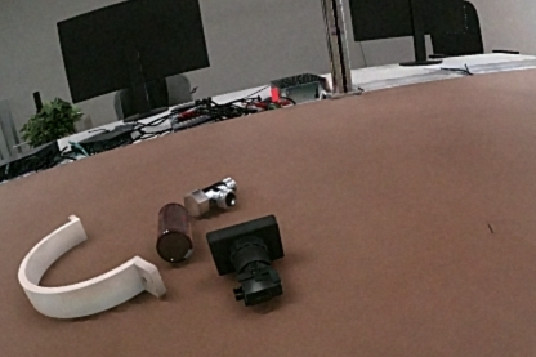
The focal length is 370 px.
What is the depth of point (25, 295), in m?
0.24
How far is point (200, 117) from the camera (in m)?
0.85
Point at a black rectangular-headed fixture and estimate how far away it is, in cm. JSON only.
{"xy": [249, 250], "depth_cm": 23.4}
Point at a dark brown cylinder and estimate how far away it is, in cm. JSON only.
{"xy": [169, 224], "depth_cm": 27.4}
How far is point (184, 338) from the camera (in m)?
0.20
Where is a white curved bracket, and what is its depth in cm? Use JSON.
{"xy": [126, 275], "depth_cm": 23.1}
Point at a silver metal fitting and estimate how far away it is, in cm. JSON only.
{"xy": [227, 191], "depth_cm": 35.2}
